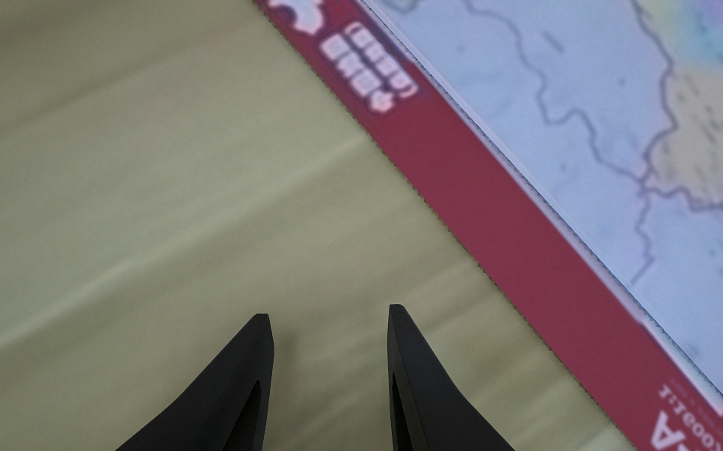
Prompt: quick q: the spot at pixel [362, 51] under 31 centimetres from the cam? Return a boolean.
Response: true

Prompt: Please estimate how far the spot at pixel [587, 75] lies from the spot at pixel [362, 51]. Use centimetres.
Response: Roughly 9.0 centimetres in a straight line.

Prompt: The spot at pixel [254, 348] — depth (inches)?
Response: Around 3.3 inches.

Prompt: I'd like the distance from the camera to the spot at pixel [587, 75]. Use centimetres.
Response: Maybe 15.8 centimetres.

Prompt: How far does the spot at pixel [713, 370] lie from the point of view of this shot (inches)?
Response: The camera is 5.8 inches from the spot at pixel [713, 370].

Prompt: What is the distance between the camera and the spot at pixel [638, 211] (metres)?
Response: Close to 0.153 metres.

